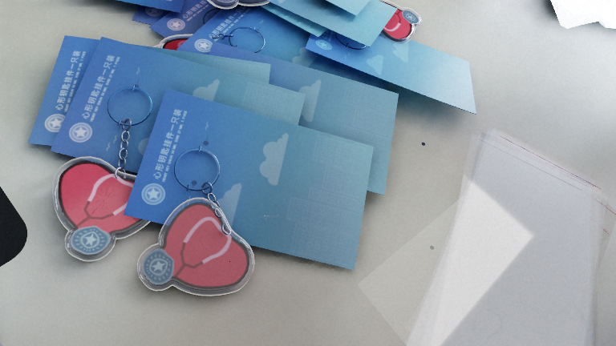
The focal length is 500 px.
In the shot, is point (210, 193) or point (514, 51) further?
point (514, 51)

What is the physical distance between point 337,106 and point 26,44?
207 millimetres

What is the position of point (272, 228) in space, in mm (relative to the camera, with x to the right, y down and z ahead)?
(-20, 32, 287)

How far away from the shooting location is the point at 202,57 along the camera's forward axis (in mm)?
330

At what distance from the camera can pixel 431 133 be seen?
369 mm

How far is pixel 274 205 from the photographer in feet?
0.957

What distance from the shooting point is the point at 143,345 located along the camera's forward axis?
243 millimetres

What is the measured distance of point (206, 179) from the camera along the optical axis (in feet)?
0.943

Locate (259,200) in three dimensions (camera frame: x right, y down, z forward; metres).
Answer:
(-0.028, 0.016, 0.290)

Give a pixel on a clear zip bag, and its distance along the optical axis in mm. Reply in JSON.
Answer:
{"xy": [572, 187], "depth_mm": 359}

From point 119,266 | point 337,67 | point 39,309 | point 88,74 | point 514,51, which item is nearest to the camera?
point 39,309

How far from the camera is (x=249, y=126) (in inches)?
11.97

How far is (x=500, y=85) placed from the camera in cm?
41.9

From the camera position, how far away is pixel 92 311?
0.246 m

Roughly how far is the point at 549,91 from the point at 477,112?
0.283ft

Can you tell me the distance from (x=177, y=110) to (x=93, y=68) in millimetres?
60

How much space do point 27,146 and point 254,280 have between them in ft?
0.495

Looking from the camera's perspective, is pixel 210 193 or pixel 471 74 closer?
pixel 210 193
